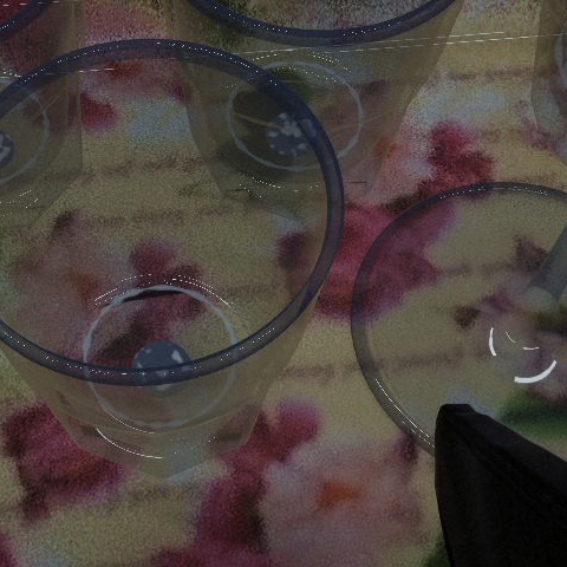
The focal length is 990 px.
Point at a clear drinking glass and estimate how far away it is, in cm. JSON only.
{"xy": [186, 167], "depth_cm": 19.3}
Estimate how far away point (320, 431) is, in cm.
21.1
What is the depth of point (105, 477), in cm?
20.8
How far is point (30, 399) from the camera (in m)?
0.217
